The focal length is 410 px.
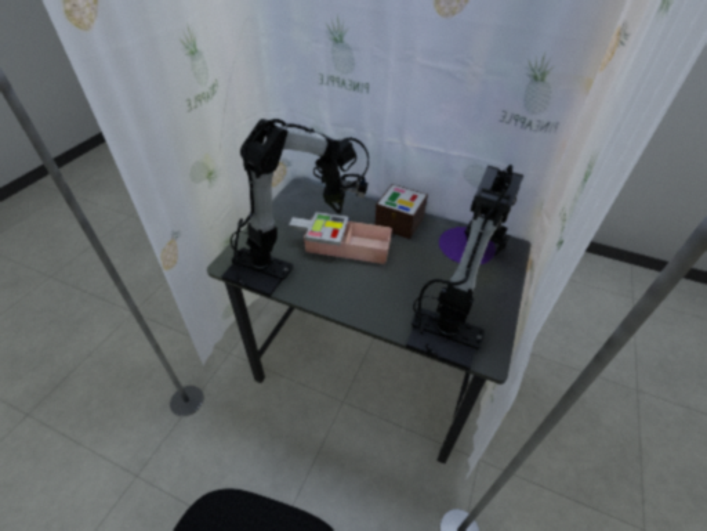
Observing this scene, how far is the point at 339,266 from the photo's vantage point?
4.494 feet

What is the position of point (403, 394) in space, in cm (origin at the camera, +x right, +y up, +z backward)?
(22.6, -57.8, -184.8)

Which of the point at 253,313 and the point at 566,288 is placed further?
the point at 566,288

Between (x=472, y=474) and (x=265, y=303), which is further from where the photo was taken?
(x=265, y=303)

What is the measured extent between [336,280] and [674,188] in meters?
1.908

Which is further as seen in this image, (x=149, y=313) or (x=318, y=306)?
(x=149, y=313)

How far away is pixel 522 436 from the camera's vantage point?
1727 millimetres

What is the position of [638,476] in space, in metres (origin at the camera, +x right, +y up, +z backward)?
(1.121, -0.828, -1.623)

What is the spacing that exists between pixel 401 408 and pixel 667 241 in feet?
5.834

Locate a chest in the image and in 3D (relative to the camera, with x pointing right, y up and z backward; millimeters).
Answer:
[408, 213], at (185, 176, -1400)

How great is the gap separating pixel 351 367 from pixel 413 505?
624 millimetres

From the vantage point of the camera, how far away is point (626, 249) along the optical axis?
2.420 meters

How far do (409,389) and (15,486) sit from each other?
1584 millimetres

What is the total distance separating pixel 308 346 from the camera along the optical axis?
2.018 m

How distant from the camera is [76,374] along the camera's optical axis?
6.212 ft

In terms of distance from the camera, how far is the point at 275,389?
1.857 m

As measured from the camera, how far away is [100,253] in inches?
45.51

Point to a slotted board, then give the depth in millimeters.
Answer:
[326, 237], 1342 millimeters

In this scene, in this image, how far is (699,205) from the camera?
6.903 feet
